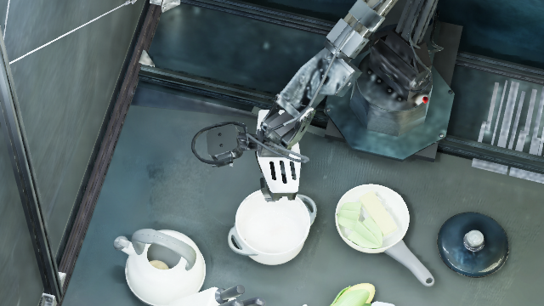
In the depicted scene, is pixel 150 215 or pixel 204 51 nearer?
pixel 150 215

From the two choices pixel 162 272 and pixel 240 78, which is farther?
pixel 240 78

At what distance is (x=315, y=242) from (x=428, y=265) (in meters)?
0.182

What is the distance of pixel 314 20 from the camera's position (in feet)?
8.067

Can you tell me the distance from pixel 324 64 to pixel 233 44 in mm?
446

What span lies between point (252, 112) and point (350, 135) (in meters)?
0.174

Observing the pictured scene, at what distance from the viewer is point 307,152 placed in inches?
92.56

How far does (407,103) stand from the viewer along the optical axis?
228.1 centimetres

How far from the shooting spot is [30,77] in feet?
6.001

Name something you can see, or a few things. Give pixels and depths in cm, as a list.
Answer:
- dark pot lid [467,243]: 225.4 cm
- white kettle [172,287]: 216.9 cm
- black-handled utensil [220,298]: 207.2 cm

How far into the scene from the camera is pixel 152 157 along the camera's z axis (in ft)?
7.667

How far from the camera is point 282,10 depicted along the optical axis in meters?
2.467

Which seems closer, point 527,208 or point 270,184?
point 270,184

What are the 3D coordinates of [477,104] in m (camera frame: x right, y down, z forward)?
(0.346, -0.082, 2.409)

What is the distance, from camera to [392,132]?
2328 mm

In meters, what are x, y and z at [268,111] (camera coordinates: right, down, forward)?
(-0.006, -0.063, 2.199)

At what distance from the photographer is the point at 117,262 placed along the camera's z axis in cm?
224.3

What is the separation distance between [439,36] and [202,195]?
497 mm
